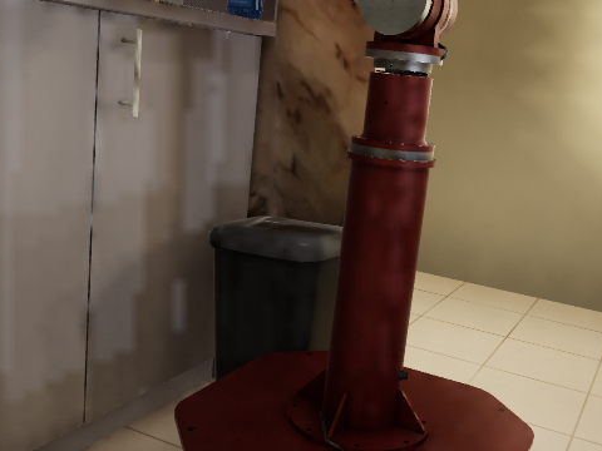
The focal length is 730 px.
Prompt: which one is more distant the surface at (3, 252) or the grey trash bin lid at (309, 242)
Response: The grey trash bin lid at (309, 242).

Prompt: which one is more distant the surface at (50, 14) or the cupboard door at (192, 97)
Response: The cupboard door at (192, 97).

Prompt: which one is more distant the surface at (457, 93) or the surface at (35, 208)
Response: The surface at (457, 93).

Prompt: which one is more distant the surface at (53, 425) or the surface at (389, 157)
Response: The surface at (53, 425).

